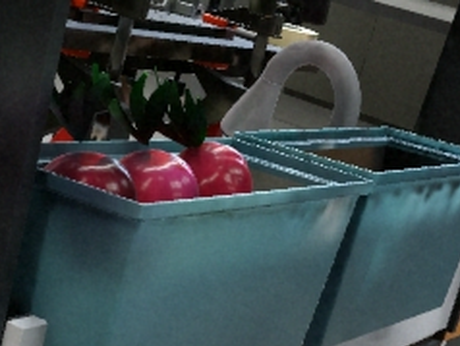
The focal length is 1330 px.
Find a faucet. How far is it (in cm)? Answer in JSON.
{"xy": [252, 111], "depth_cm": 107.3}
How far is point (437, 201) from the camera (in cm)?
90.8
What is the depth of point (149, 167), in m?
0.66
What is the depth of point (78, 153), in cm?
63.5
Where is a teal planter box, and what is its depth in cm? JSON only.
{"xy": [391, 285], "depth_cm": 89.6}
